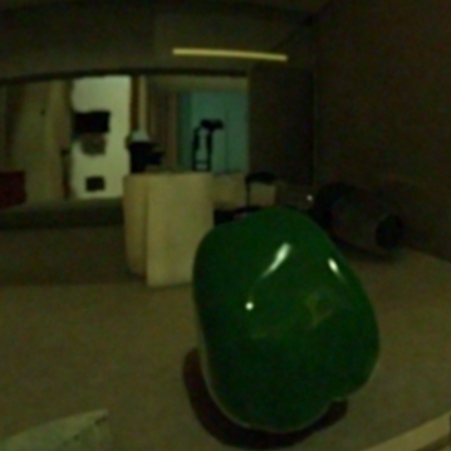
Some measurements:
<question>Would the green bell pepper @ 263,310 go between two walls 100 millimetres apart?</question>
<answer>yep</answer>
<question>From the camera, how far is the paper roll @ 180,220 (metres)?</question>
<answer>0.307 metres</answer>
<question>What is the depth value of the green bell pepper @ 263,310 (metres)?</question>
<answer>0.104 metres</answer>
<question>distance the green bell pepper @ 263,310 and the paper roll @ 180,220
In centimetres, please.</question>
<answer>22.1 centimetres</answer>
